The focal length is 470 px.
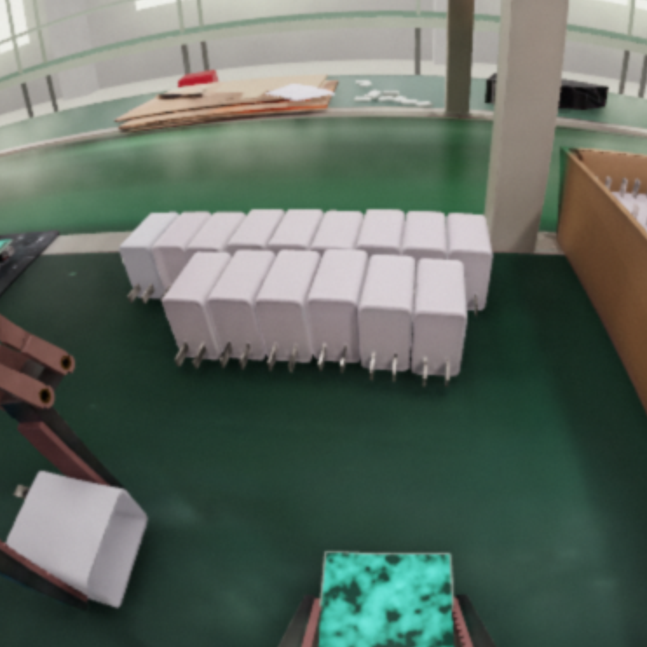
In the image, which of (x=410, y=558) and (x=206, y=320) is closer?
(x=410, y=558)

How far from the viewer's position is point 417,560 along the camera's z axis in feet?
0.511

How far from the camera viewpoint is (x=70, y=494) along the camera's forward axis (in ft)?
0.584

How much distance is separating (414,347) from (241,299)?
0.099 m

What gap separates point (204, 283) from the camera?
27.3 centimetres

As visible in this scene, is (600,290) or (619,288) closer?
(619,288)

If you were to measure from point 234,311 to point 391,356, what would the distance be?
0.305 feet

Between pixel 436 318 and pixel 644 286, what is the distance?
0.395 feet

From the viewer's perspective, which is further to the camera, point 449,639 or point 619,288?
point 619,288

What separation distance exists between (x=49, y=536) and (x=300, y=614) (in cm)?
11.1

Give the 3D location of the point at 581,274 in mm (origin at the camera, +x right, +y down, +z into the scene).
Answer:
(195, -36, 315)

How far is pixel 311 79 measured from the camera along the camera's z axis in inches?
35.62

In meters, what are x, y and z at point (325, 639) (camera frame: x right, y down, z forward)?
(-0.003, 0.108, 0.136)

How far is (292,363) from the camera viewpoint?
0.870 ft

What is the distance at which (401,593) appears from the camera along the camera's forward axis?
0.480 ft

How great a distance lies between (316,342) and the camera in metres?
0.273

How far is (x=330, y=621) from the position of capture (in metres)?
0.141
